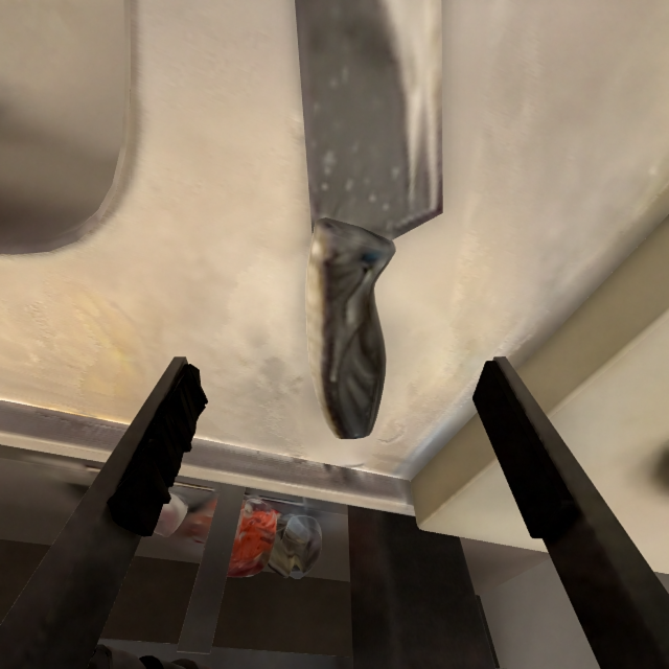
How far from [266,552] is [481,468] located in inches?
39.82

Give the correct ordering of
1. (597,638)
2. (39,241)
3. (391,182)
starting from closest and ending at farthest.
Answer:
(597,638)
(391,182)
(39,241)

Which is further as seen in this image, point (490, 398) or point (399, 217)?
point (399, 217)

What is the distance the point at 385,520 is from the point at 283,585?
3.708 ft

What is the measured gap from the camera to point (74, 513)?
0.07 m

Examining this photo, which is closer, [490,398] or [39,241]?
[490,398]

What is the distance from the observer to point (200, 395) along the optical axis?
0.12m

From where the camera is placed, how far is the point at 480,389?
4.55 inches

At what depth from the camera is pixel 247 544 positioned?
0.96 m

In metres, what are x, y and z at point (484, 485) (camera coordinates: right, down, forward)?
(0.090, 0.090, 0.202)

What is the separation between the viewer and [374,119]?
0.11 m

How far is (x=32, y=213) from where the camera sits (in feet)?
0.56

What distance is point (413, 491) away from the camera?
0.826 ft

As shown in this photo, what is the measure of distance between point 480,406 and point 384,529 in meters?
0.50

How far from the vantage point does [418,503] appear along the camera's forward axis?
0.24 meters

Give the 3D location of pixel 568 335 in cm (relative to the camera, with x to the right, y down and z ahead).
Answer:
(11.4, 0.0, 16.5)

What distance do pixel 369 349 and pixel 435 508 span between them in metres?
0.13
